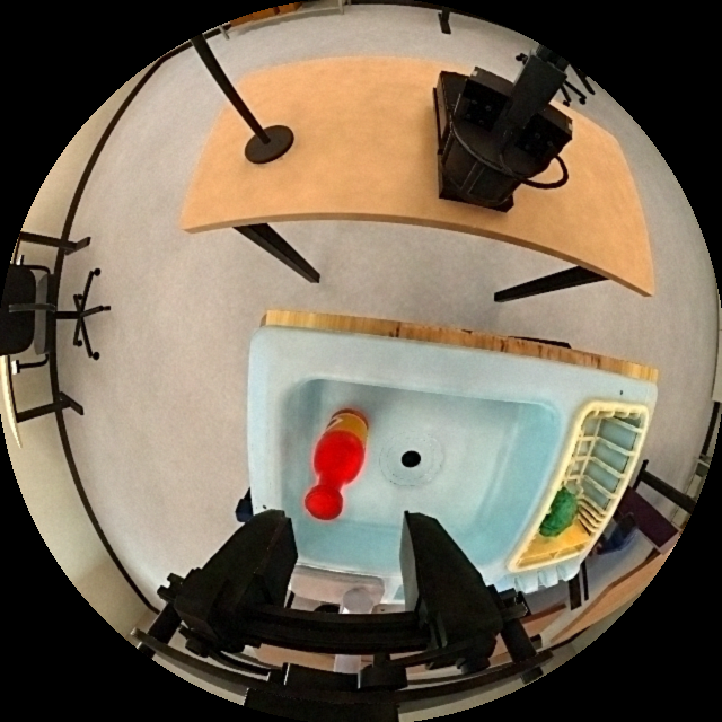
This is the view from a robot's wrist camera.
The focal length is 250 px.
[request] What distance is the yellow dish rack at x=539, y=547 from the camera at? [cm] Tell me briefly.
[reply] The depth is 15.9cm.
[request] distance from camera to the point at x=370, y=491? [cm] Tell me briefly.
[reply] About 21.6cm from the camera.
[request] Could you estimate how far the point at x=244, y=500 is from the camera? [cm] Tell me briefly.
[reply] Depth: 23.6cm.
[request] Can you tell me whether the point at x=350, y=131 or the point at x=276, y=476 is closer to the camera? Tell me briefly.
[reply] It's the point at x=276, y=476.
